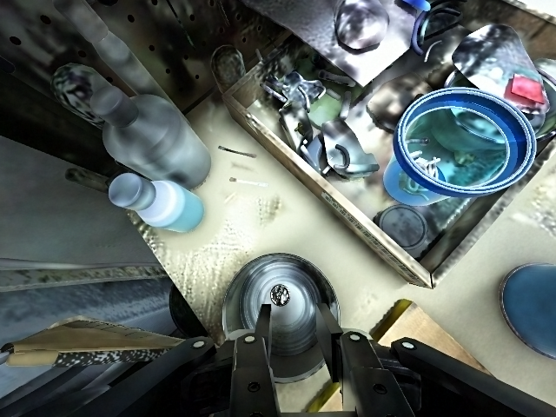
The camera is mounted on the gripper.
Comparing the hanging pentagonal packaging seen at (48, 346) with the light blue bottle seen at (187, 205), the object at greater depth is the light blue bottle.
The distance from the camera to the grey bottle seen at (177, 150) is 16 centimetres.
Seen from the camera, the blue-rimmed tub seen at (495, 152) lies at a depth of 14 centimetres.
The scene depth at the point at (189, 60) is 23 centimetres.
The scene depth at the point at (489, 259) is 17 centimetres.
The distance from the camera to the point at (180, 327) comes out to 62 centimetres.
